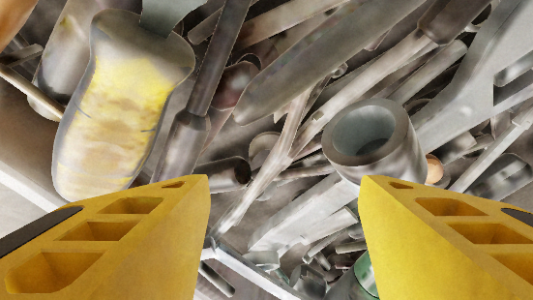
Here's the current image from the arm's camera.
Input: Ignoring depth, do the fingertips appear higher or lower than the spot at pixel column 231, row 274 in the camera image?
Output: Higher
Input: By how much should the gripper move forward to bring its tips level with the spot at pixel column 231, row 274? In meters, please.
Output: 0.060 meters
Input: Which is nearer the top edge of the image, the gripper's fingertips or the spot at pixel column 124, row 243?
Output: The gripper's fingertips
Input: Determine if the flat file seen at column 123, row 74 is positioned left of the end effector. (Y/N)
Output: Y
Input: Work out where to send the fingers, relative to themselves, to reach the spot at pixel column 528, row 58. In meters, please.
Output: Right: 0.105 meters, up: 0.029 meters and forward: 0.048 meters
